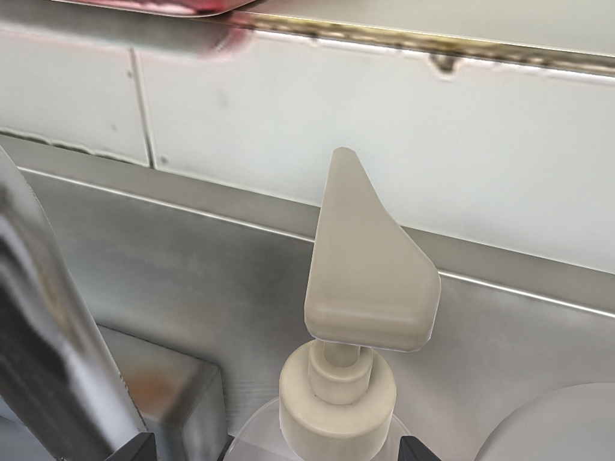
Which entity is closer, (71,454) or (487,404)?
(71,454)

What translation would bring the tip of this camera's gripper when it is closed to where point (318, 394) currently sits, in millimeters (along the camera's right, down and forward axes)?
(9, -7, 18)

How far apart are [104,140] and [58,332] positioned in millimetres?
162

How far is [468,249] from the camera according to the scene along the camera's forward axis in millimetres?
182

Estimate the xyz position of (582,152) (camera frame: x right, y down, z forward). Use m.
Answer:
(0.091, -0.026, 0.156)

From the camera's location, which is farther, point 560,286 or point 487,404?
point 487,404

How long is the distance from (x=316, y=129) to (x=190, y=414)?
0.15m

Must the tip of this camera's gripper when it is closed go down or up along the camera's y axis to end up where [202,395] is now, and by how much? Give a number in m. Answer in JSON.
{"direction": "down", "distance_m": 0.035}

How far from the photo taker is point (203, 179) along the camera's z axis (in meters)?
0.22

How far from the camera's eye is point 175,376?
0.803 ft

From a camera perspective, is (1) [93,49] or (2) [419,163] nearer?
(2) [419,163]

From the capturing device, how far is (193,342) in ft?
0.82

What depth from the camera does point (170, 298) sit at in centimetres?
23.6

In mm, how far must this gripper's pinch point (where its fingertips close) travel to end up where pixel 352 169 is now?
69

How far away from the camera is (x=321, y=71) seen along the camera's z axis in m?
0.17

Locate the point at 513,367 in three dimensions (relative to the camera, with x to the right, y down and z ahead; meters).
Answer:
(0.080, 0.053, 0.183)

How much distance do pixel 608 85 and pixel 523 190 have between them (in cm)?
4.2

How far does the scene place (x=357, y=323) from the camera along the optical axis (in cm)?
7.8

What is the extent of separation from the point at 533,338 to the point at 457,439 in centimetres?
7.6

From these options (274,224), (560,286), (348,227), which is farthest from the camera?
(274,224)

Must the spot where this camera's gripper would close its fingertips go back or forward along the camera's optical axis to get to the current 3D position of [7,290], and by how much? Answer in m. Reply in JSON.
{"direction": "back", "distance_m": 0.024}

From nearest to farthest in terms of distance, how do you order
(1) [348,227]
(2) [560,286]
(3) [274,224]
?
(1) [348,227] < (2) [560,286] < (3) [274,224]

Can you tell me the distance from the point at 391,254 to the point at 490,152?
0.10m

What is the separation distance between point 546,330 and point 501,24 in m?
0.11

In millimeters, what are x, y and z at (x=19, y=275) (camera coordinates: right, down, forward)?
(-47, 7, 77)

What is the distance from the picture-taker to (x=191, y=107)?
20.0 cm

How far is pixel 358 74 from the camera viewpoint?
0.550 feet
